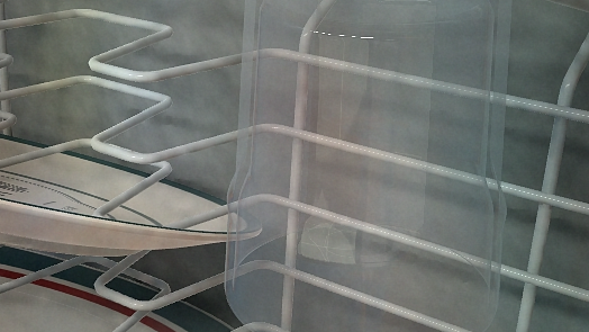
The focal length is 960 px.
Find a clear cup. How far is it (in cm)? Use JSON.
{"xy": [325, 107], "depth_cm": 21.5}
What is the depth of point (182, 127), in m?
0.380
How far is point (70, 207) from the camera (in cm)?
32.2
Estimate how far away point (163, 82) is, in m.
0.379
